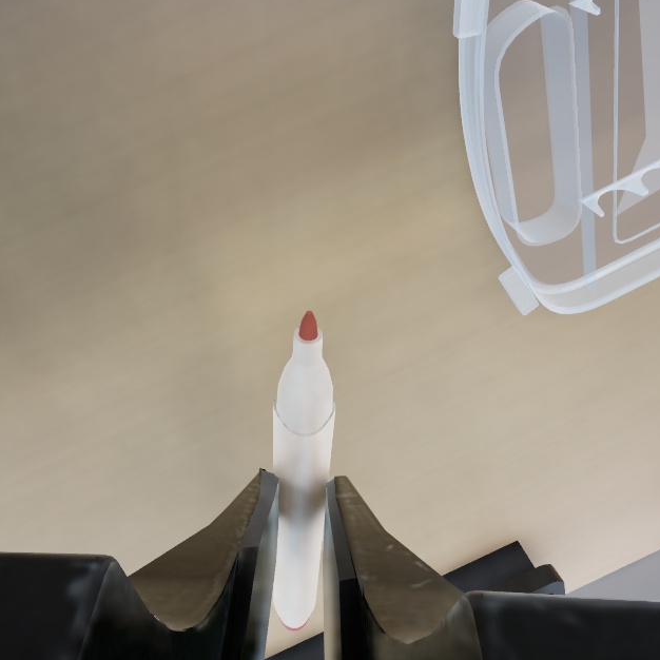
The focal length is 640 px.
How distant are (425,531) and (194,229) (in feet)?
0.66

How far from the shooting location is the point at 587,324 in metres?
0.24

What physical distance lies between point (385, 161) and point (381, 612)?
4.95 inches

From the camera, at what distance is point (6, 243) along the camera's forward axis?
149 mm

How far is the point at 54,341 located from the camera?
170 millimetres

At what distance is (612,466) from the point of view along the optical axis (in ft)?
1.05

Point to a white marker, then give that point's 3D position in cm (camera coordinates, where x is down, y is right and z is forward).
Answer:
(303, 387), at (1.0, -0.5, 11.4)

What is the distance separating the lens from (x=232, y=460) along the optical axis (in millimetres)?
224

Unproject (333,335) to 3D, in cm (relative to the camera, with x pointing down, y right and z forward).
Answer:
(0.2, 0.1, 20.2)

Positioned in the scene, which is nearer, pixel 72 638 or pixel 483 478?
pixel 72 638

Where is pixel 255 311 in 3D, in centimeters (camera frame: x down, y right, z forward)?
(-0.5, -2.2, 18.6)

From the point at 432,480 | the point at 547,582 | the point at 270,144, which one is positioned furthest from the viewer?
the point at 547,582

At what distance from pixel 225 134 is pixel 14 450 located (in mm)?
115

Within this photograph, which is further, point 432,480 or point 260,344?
point 432,480

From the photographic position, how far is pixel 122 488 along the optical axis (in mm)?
214

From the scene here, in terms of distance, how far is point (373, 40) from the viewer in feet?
0.49

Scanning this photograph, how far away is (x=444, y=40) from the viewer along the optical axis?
0.15m

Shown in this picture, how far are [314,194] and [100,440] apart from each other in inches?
4.01
